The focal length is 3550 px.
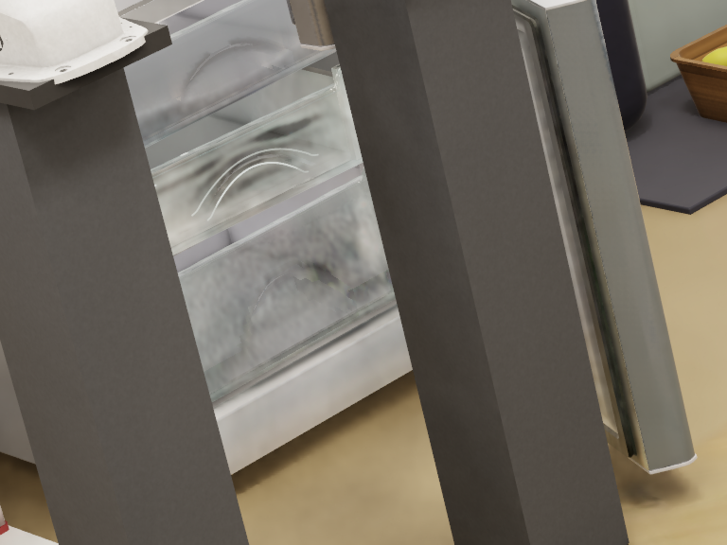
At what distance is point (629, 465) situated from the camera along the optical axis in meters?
4.267

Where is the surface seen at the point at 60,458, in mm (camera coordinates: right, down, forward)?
(-312, 191, 3650)

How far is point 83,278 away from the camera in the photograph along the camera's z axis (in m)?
3.525

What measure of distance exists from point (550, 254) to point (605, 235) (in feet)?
0.348

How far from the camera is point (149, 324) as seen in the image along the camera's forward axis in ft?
11.766

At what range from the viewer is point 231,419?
14.444 feet

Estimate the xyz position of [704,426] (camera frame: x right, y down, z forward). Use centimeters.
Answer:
(41.5, 18.7, 431.9)

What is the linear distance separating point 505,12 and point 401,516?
736 millimetres

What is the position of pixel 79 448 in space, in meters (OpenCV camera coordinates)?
(-0.288, 0.179, 3.609)

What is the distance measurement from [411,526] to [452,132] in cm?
63.3

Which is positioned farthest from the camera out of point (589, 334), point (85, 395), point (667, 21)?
point (667, 21)

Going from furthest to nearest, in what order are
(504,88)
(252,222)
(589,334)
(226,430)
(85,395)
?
(252,222), (226,430), (589,334), (504,88), (85,395)

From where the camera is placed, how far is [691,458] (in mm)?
4126

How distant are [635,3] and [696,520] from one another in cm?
142.0

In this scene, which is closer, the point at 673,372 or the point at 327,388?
the point at 673,372

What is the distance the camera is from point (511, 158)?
12.691 ft

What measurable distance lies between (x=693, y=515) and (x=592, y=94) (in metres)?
0.523

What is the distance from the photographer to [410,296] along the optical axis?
3.956m

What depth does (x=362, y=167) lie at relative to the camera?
14.872 ft

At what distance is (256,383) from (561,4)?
789 mm

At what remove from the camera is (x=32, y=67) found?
3405 mm

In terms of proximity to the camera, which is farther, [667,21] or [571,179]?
[667,21]

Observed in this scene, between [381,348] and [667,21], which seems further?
[667,21]
